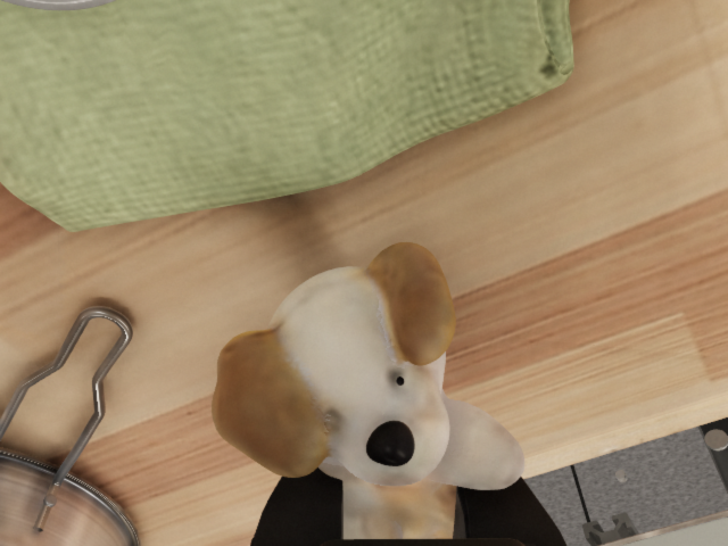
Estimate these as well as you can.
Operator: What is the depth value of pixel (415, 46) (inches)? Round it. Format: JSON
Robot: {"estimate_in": 5}
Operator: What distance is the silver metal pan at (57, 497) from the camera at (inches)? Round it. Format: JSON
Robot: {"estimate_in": 8}
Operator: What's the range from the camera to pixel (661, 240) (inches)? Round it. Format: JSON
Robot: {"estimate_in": 6}
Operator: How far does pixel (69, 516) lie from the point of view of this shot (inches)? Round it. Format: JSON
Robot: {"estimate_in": 8}
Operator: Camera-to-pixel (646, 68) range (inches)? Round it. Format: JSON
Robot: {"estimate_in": 5}
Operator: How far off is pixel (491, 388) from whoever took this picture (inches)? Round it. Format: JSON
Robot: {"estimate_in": 7}
